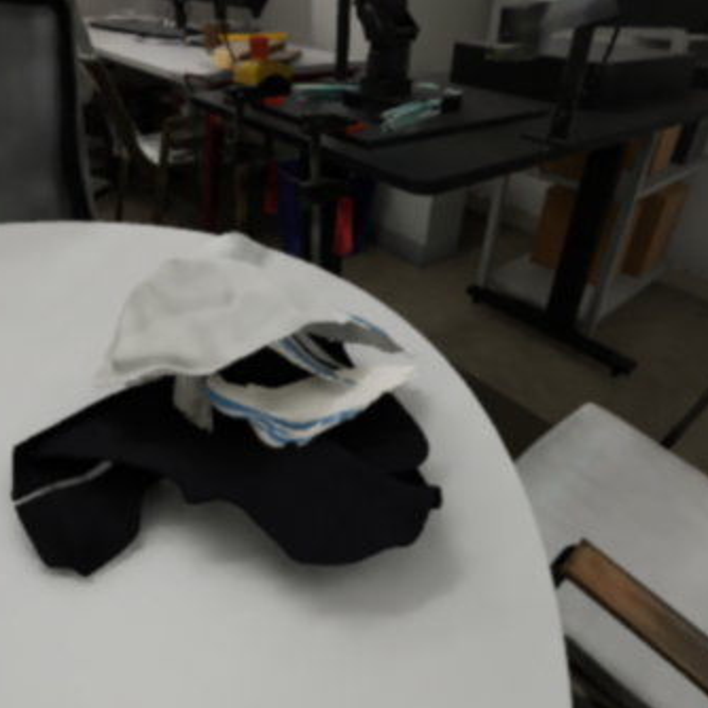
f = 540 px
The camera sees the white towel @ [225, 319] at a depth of 339 millimetres.
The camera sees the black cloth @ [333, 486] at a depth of 335 millimetres.
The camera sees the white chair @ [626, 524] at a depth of 763 millimetres.
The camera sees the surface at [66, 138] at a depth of 936 millimetres.
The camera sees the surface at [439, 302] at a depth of 1980 millimetres.
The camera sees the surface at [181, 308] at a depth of 362 millimetres.
